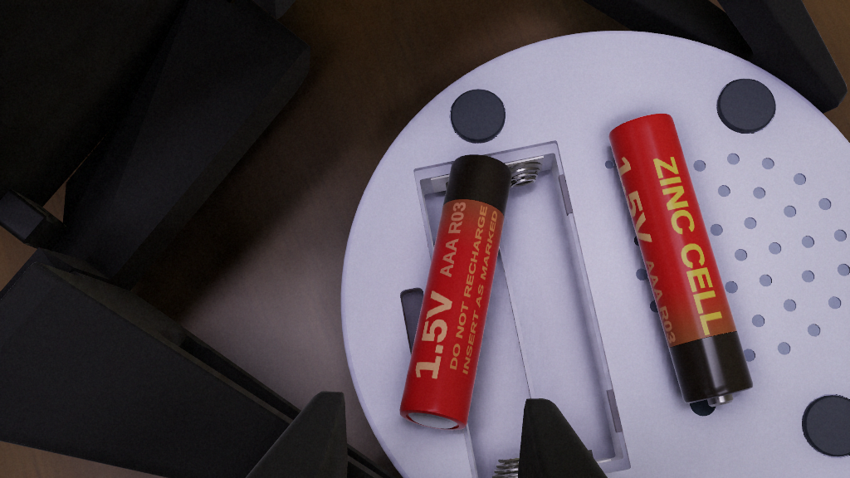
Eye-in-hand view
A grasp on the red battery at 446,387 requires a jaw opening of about 1.0cm.
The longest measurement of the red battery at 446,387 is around 4.4cm.
